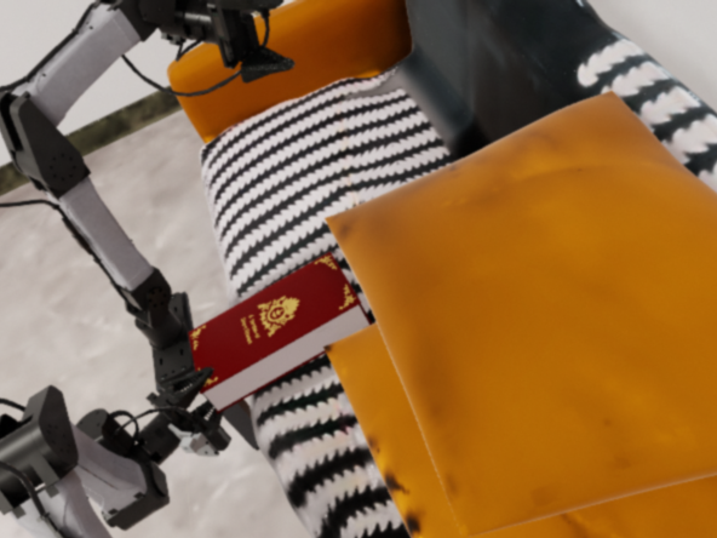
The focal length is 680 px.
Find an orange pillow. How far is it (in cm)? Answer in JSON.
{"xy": [476, 284], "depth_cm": 58.7}
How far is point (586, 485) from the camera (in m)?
0.472
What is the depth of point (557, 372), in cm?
50.9
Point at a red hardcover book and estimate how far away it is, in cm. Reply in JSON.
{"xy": [316, 296], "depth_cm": 105.7}
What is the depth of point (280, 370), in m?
1.030
